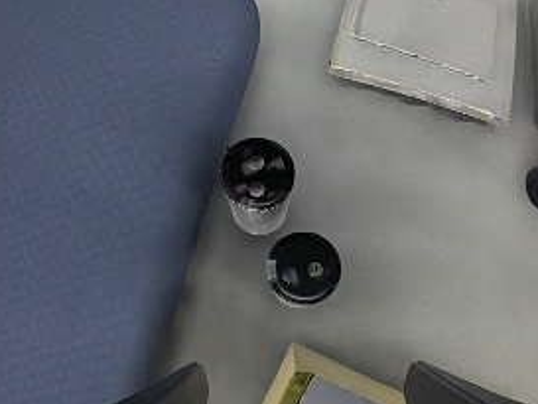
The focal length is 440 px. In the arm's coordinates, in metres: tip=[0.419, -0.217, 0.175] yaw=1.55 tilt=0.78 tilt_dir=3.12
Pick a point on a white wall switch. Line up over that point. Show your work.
White wall switch: at (406, 0)
Where the gripper would land: (298, 335)
Error right in the picture: about 0.056 m
Error up in the picture: about 0.166 m
Picture right, in the arm's axes = (cos(yaw), sin(yaw)) = (cos(1.55), sin(1.55)) = (0.021, 1.000)
Picture up, in the arm's axes = (-sin(yaw), cos(yaw)) = (-1.000, 0.021)
Move = error right * picture right + error up * picture up = 0.056 * (0.021, 1.000) + 0.166 * (-1.000, 0.021) = (-0.165, 0.059) m
Goal = tip + move = (0.419, -0.217) + (-0.165, 0.059) = (0.254, -0.158) m
Length of the move = sqrt((-0.165)^2 + 0.059^2) = 0.175 m
Lined up already (within 0.02 m)? 0.175 >= 0.02, so no
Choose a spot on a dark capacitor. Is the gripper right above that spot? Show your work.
Dark capacitor: at (294, 280)
Where the gripper would land: (298, 335)
Error right in the picture: about -0.003 m
Error up in the picture: about 0.025 m
Picture right, in the arm's axes = (cos(yaw), sin(yaw)) = (cos(1.55), sin(1.55)) = (0.021, 1.000)
Picture up, in the arm's axes = (-sin(yaw), cos(yaw)) = (-1.000, 0.021)
Move = error right * picture right + error up * picture up = -0.003 * (0.021, 1.000) + 0.025 * (-1.000, 0.021) = (-0.025, -0.002) m
Goal = tip + move = (0.419, -0.217) + (-0.025, -0.002) = (0.394, -0.219) m
Length of the move = sqrt((-0.025)^2 + (-0.002)^2) = 0.025 m
Lined up (within 0.02 m)? 0.025 >= 0.02, so no
